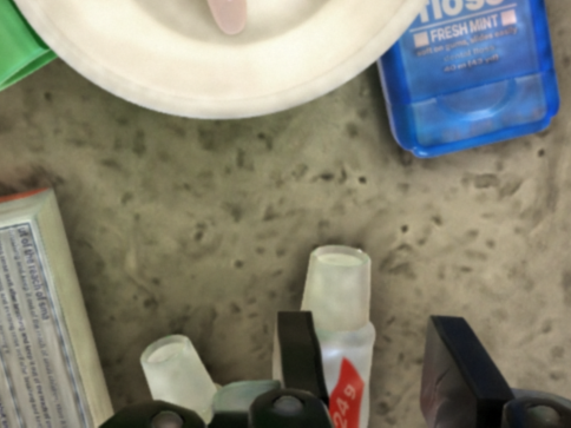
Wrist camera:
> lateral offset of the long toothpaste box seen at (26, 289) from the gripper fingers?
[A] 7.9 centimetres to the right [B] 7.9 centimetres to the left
B
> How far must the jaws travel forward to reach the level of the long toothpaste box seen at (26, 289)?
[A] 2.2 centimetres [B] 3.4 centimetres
B
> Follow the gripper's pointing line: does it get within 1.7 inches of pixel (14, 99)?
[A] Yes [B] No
B
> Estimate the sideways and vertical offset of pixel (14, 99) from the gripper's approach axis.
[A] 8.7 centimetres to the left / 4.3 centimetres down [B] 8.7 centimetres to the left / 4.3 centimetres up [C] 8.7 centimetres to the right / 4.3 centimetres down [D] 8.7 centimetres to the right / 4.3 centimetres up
B
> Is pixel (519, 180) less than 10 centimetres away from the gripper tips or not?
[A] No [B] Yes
B
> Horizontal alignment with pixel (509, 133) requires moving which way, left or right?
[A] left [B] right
B
